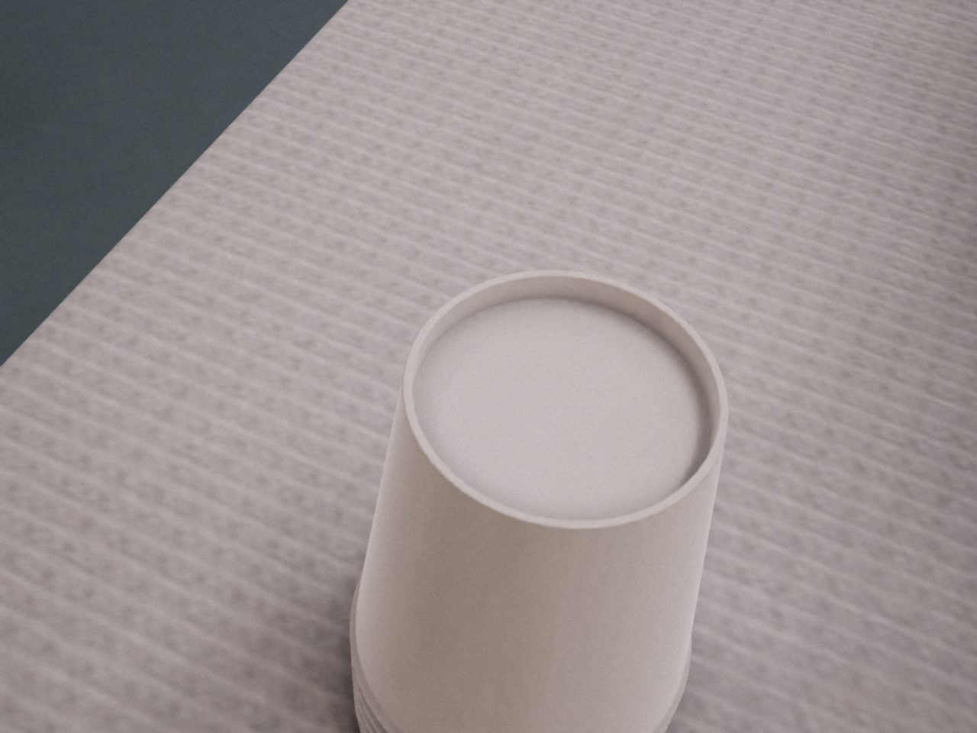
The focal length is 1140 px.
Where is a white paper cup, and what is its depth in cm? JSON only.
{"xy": [562, 434], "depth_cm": 18.3}
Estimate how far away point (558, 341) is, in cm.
19.5
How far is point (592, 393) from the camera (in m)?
0.19
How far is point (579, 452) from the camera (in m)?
0.18
